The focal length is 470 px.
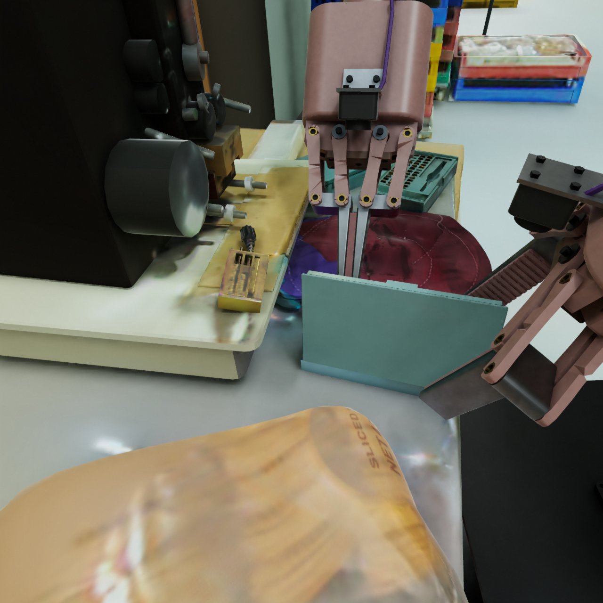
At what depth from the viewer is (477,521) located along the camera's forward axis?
668 mm

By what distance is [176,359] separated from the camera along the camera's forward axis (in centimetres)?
31.9

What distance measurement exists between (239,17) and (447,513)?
7.007 feet

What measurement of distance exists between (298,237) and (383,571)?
333 millimetres

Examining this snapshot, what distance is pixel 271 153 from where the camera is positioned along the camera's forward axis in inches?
35.23

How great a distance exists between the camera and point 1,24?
224 millimetres

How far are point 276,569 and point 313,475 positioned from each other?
36 mm

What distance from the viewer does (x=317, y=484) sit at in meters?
0.180

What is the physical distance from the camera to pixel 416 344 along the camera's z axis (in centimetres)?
28.8

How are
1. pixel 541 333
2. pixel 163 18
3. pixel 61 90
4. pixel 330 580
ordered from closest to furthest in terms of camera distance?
pixel 330 580 < pixel 61 90 < pixel 163 18 < pixel 541 333

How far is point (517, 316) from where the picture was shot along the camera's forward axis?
0.205 meters

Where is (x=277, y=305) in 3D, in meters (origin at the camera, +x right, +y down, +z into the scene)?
(-0.020, 0.003, 0.385)

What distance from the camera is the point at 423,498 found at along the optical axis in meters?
0.261

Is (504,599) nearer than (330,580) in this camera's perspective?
No

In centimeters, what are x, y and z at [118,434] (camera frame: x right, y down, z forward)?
(-11.7, 8.5, 30.4)

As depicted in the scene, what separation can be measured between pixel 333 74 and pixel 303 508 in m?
0.281

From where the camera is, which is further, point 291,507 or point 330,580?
point 291,507
